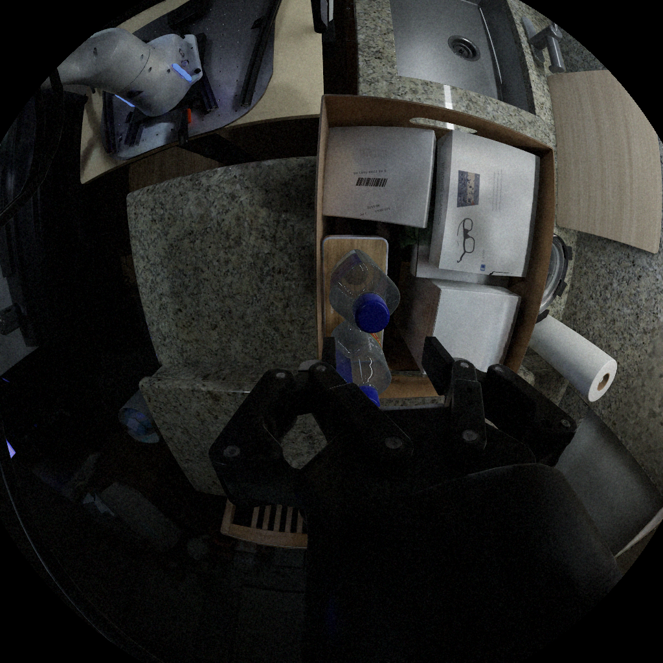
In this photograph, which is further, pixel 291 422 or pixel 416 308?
pixel 416 308

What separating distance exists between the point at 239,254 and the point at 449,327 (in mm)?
443

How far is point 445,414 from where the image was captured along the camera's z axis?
0.09 m

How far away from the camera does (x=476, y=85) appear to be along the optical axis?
452 millimetres

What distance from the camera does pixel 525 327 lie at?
335 millimetres

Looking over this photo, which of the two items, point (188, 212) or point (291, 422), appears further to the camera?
point (188, 212)

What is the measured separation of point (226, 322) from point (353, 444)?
582 millimetres

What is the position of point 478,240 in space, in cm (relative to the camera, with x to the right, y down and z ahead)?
(19.5, -12.1, 29.7)

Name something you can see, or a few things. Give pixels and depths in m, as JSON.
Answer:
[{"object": "paper towel roll", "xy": [560, 345], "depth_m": 0.451}, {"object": "cutting board", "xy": [594, 206], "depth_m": 0.345}, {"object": "bottle", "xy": [348, 276], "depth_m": 0.251}, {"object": "bar chair", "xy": [258, 535], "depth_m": 0.767}, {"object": "white carton", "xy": [478, 199], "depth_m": 0.276}]

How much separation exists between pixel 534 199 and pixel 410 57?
2.045 feet

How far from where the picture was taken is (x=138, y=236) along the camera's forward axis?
0.50 meters

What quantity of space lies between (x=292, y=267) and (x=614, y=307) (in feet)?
2.64

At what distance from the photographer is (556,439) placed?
0.224 ft

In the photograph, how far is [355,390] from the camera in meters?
0.10

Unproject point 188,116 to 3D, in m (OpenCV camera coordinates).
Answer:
(-0.289, -0.435, 0.347)

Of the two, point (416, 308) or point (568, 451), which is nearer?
point (416, 308)

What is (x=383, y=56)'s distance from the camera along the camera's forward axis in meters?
0.33

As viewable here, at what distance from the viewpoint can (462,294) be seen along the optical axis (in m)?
0.33
